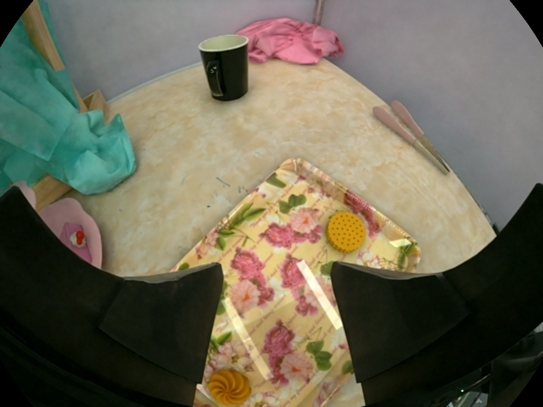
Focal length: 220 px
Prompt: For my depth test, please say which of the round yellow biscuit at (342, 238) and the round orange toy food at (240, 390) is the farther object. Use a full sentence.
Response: Between the round orange toy food at (240, 390) and the round yellow biscuit at (342, 238), the one that lies farther from the camera is the round yellow biscuit.

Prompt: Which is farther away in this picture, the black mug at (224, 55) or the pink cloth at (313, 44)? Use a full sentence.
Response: In terms of distance to the camera, between the black mug at (224, 55) and the pink cloth at (313, 44) the larger belongs to the pink cloth.

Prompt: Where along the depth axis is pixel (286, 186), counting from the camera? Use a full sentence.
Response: From where the picture was taken, pixel (286, 186) is about 270 millimetres away.

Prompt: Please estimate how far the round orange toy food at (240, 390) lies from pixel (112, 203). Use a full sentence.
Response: In the real scene, the round orange toy food at (240, 390) and pixel (112, 203) are separated by 292 millimetres, point to point.

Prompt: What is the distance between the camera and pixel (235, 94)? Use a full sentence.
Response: Relative to the camera, pixel (235, 94) sits at a depth of 350 millimetres.

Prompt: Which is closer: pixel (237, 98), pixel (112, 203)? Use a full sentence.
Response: Out of pixel (237, 98) and pixel (112, 203), closest to the camera is pixel (112, 203).

